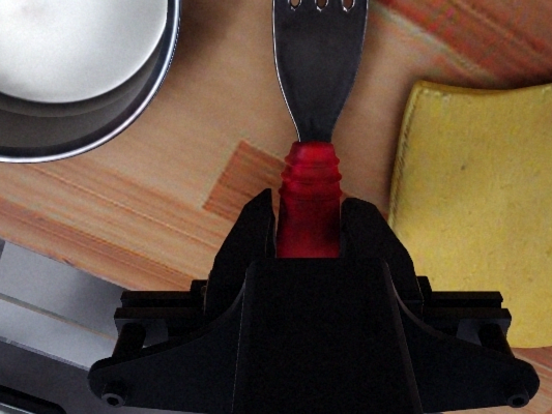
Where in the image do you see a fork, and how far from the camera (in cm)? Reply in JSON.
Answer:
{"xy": [331, 59], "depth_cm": 15.4}

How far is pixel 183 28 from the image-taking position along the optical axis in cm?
16.8

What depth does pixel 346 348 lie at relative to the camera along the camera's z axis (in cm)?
8.9

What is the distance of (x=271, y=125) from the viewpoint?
0.603 feet

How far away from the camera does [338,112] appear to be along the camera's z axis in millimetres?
160

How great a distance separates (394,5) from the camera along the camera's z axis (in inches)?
6.40

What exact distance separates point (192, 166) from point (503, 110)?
104 millimetres

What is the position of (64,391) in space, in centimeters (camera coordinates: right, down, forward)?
(-11.2, 9.8, 29.5)

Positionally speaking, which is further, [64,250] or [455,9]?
[64,250]

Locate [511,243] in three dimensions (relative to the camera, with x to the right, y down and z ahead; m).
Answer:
(0.085, 0.013, 0.198)

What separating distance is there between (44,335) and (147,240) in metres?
0.628

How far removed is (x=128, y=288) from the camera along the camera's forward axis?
222 millimetres

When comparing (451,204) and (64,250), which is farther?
(64,250)

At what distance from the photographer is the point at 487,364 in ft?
0.397

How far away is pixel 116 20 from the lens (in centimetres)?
16.6

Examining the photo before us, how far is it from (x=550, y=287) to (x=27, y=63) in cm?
19.9

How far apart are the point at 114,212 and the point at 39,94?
4.8 cm
